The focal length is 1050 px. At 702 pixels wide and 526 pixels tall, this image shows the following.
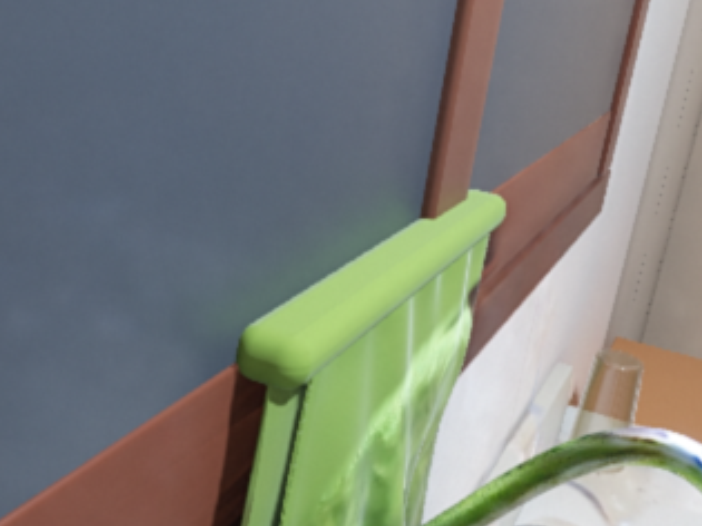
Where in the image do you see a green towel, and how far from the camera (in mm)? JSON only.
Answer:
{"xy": [346, 493], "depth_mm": 404}

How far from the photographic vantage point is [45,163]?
22.3 centimetres

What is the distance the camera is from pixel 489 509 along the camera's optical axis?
17.43 inches

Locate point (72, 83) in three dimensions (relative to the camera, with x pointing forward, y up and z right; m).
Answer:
(0.225, 0.038, -0.059)

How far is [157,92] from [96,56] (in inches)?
1.09

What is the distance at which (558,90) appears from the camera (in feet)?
2.432

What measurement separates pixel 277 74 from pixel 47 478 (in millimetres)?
136

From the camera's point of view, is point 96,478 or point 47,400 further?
point 96,478

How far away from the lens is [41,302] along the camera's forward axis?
23.3 centimetres

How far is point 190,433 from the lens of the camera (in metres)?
0.317

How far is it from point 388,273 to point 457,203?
12.9 centimetres

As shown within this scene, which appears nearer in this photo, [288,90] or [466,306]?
[288,90]

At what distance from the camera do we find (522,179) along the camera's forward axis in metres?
0.695

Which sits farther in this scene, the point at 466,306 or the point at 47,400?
the point at 466,306

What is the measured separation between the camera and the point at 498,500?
440 millimetres

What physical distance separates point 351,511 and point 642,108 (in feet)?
3.359

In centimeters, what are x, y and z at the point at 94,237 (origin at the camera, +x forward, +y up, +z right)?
(24.7, 0.6, -6.0)

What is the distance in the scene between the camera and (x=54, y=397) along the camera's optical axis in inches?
9.72
